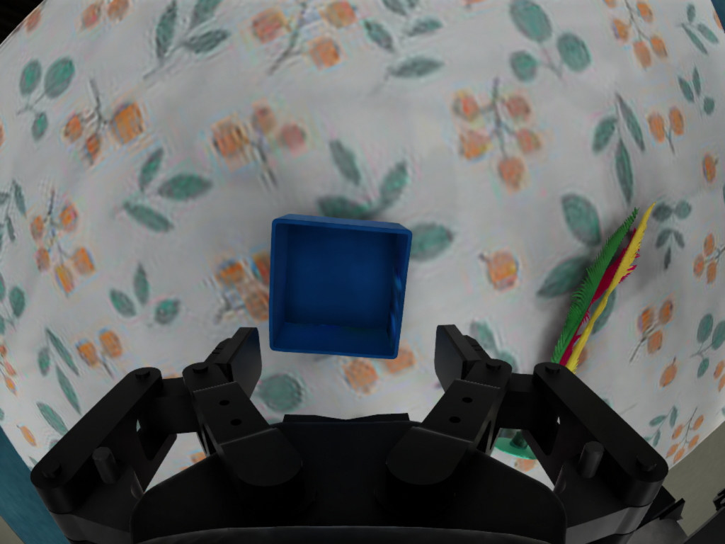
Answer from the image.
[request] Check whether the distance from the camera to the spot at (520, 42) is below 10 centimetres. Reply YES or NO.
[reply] NO.
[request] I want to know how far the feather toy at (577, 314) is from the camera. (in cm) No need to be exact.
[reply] Roughly 21 centimetres.
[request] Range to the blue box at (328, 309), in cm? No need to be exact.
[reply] Roughly 20 centimetres.
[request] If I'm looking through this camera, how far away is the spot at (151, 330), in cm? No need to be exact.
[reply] Roughly 22 centimetres.
